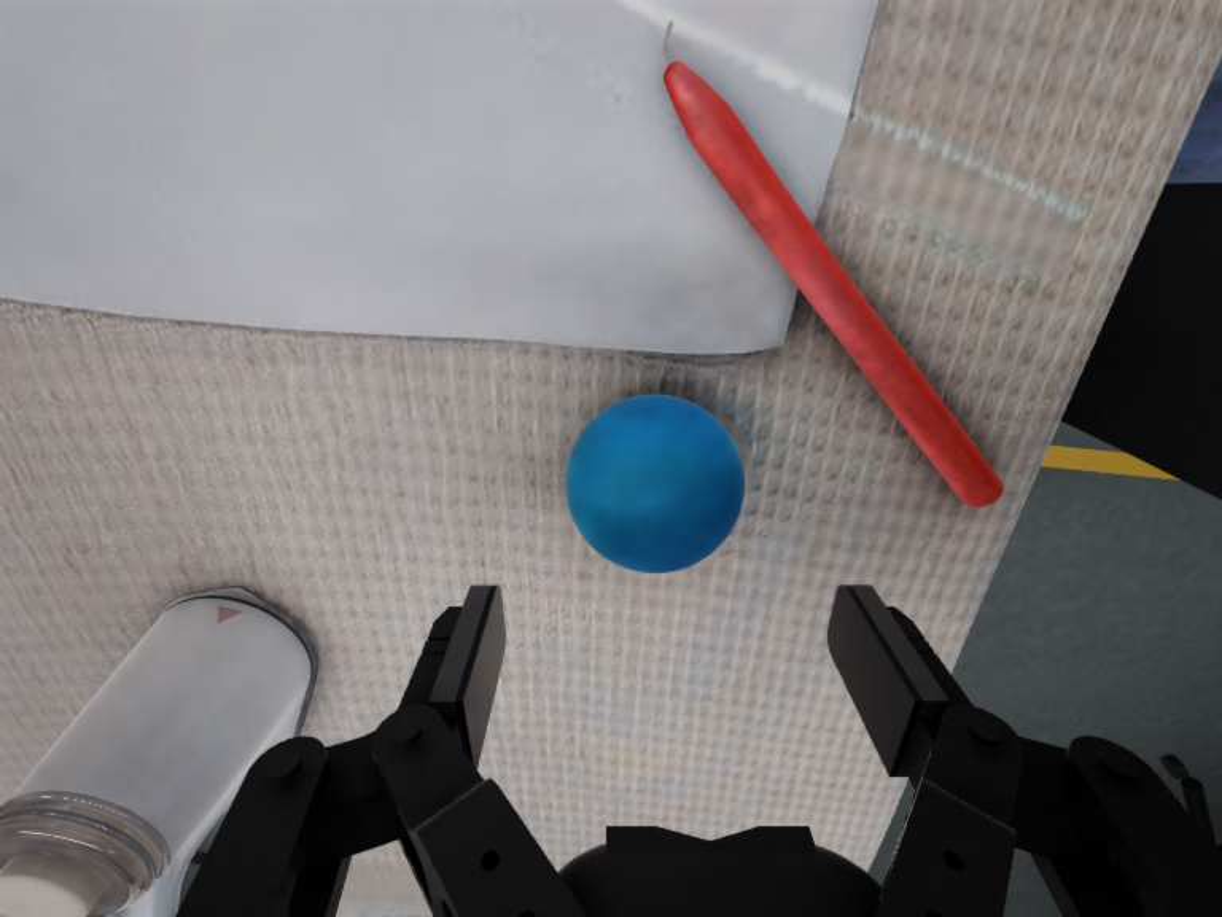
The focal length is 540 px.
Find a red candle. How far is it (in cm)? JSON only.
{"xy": [902, 378], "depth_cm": 19.4}
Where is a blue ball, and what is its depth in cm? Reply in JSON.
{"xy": [645, 467], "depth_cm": 16.6}
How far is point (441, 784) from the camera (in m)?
0.087
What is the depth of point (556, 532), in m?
0.240
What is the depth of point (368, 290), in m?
0.191
